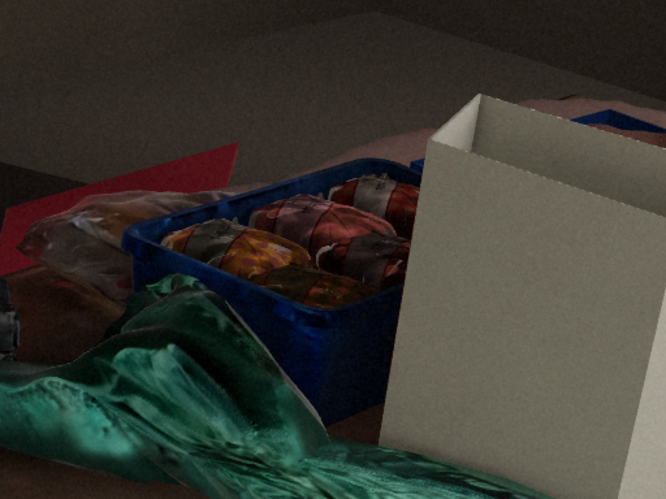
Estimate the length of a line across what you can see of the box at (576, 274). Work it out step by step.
Actual span ~ 41.5 cm
Endpoints: (524, 485), (612, 133)
Apparent span = sqrt((612 - 524)**2 + (485 - 133)**2) = 363 px
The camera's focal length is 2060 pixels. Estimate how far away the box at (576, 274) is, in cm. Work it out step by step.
Distance from the camera = focal length * actual span / apparent span = 2060 * 41.5 / 363 = 235.5 cm
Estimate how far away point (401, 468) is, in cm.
228.1
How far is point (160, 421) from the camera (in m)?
2.276
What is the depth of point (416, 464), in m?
2.296
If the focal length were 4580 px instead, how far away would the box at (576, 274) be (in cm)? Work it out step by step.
Distance from the camera = focal length * actual span / apparent span = 4580 * 41.5 / 363 = 523.6 cm
